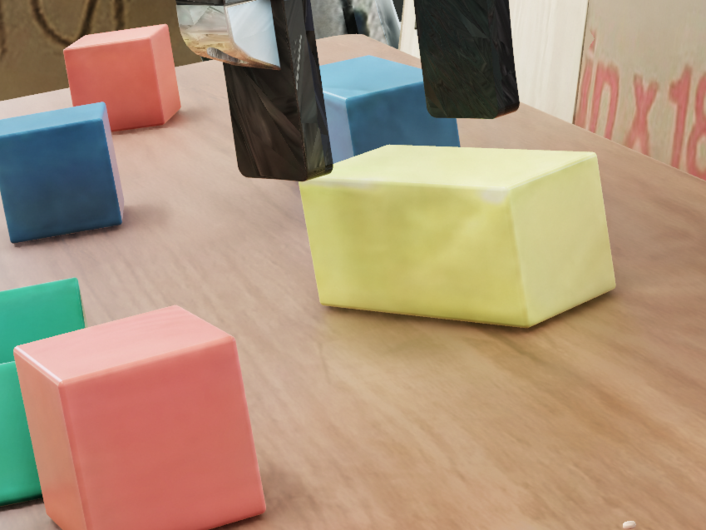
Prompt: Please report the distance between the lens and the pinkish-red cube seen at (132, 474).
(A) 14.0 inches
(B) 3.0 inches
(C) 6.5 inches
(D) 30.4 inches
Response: A

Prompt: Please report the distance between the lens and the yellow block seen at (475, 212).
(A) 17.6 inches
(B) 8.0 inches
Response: A

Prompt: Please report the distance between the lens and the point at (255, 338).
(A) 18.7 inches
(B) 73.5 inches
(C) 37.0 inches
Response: A

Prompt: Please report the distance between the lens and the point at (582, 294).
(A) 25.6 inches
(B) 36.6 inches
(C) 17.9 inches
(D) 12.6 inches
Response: C

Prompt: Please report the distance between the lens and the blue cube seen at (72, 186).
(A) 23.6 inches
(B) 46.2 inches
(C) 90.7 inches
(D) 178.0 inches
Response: A

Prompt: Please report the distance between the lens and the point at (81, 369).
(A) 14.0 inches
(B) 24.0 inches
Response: A

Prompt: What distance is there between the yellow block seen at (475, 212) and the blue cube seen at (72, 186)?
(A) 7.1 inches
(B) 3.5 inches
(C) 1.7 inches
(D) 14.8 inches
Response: A

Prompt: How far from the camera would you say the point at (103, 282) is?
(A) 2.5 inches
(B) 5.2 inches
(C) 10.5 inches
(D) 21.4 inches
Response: D

